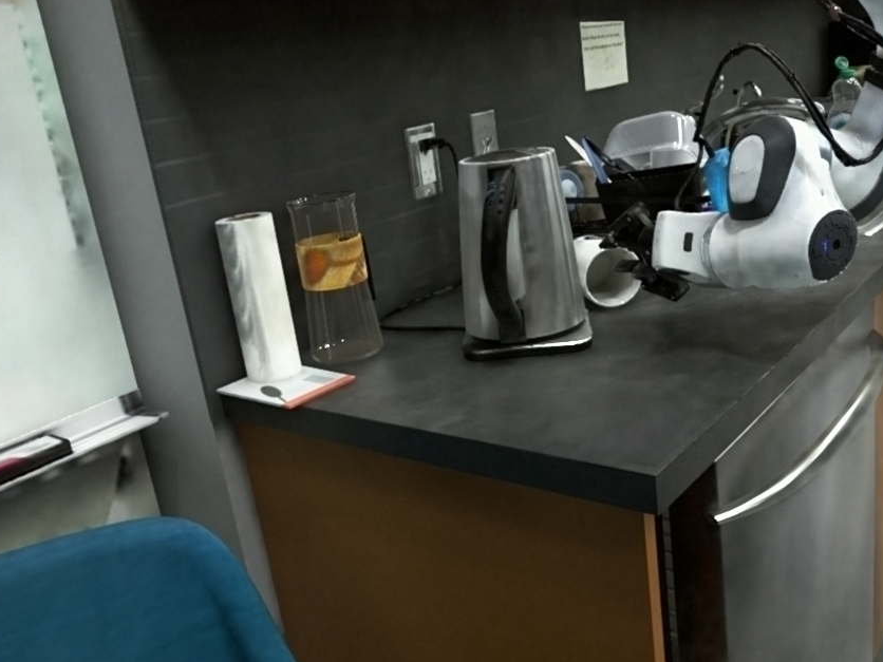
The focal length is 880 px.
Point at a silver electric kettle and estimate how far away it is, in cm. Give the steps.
Position in the image: (547, 302)
Opposite edges: (504, 149), (528, 343)
Size in pixels = √((528 − 504)² + (343 − 149)²) = 195 px
Actual size ≈ 23.6 cm
Depth = focal length × actual size / size in pixels = 880 × 23.6 / 195 = 106.5 cm
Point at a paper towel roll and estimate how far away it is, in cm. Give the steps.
Position in the image: (274, 361)
Opposite edges: (242, 214), (275, 382)
Size in pixels = √((275 − 242)² + (382 − 214)²) = 171 px
Actual size ≈ 21.3 cm
Depth = focal length × actual size / size in pixels = 880 × 21.3 / 171 = 109.6 cm
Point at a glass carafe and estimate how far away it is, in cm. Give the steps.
Position in the image: (335, 292)
Opposite edges: (321, 193), (349, 362)
Size in pixels = √((349 − 321)² + (362 − 193)²) = 171 px
Actual size ≈ 22.9 cm
Depth = focal length × actual size / size in pixels = 880 × 22.9 / 171 = 117.8 cm
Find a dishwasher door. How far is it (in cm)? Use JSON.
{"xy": [803, 581], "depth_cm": 108.4}
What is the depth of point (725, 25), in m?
2.238
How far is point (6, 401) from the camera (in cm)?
106.6
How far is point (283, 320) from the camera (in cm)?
109.6
